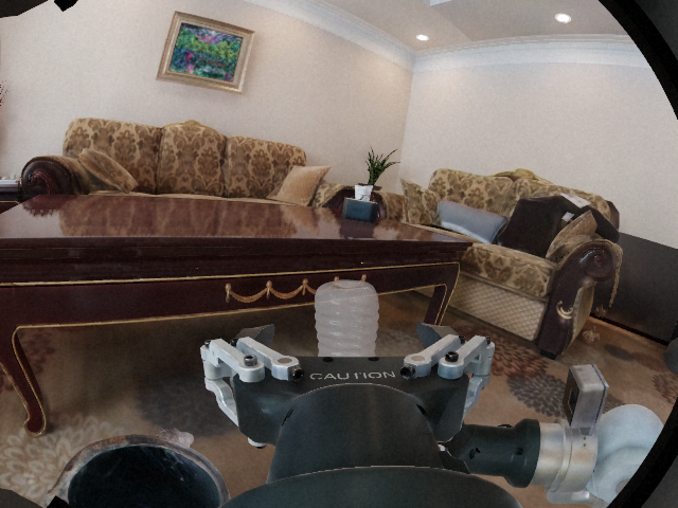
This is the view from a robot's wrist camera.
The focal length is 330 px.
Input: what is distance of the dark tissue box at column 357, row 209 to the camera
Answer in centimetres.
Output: 142.5
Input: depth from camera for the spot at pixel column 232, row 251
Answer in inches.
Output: 28.0
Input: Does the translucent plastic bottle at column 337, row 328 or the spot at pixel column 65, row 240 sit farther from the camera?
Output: spot at pixel column 65, row 240
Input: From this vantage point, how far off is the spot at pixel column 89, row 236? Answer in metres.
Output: 0.496
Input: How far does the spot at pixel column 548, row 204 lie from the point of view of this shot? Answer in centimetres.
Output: 163.5
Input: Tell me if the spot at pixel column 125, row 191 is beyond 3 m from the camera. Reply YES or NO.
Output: NO
